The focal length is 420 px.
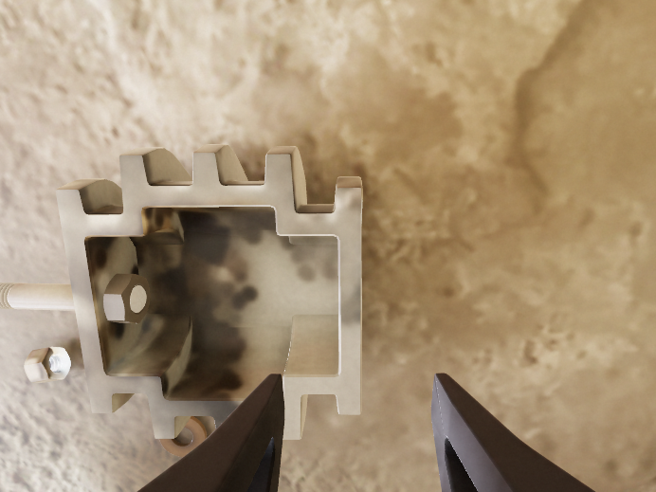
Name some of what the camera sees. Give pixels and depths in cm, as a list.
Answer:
- small silver nut (45, 367): 19.0 cm
- grey notched open casing (257, 272): 17.2 cm

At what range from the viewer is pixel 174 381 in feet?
0.527

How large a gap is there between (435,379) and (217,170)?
88mm

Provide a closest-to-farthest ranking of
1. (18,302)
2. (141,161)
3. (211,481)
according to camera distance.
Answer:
(211,481) < (141,161) < (18,302)

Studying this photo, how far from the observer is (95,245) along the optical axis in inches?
5.69

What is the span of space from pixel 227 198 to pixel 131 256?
0.197 ft

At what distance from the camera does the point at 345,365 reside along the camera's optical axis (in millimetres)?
146

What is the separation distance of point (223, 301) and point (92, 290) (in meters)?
0.049

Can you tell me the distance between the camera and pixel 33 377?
19.2cm

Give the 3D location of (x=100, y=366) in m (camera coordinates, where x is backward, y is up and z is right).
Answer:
(-0.150, -0.042, -0.080)

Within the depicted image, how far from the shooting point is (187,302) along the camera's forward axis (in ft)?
0.578

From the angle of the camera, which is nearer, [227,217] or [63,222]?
[63,222]

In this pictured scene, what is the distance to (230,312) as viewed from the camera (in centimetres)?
17.6

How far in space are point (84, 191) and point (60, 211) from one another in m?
0.010

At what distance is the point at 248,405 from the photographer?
0.086 m

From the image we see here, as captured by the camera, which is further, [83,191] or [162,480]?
[83,191]

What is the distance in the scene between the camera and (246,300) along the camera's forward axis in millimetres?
175

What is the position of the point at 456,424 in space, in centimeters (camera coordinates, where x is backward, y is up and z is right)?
(-8.3, -3.5, 2.5)
